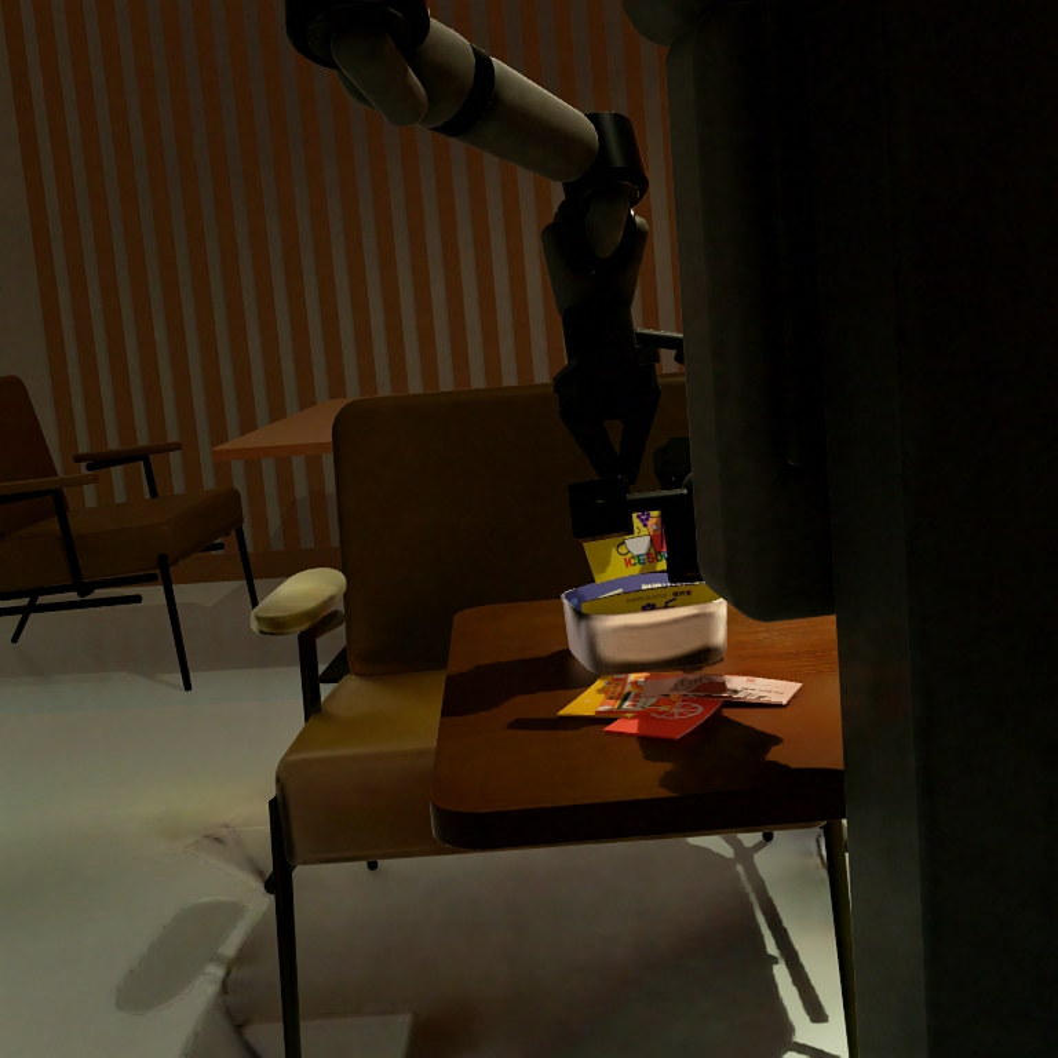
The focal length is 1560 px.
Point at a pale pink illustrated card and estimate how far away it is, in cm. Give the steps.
Pixel: (701, 689)
Endpoints: (643, 684), (797, 691)
Size in pixels = sqrt((797 - 643)^2 + (691 - 684)^2) = 154 px
Real size ≈ 11.5 cm
Depth = focal length * real size / size in pixels = 1560 * 11.5 / 154 = 116.5 cm
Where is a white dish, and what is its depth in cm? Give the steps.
Pixel: (671, 644)
Endpoints: (567, 632), (727, 639)
Size in pixels = sqrt((727 - 567)^2 + (639 - 632)^2) = 160 px
Real size ≈ 13.2 cm
Depth = focal length * real size / size in pixels = 1560 * 13.2 / 160 = 128.7 cm
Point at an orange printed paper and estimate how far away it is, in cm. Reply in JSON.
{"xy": [627, 689], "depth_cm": 118.0}
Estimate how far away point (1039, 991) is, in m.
0.634
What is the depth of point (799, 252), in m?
0.694
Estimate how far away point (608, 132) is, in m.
1.164
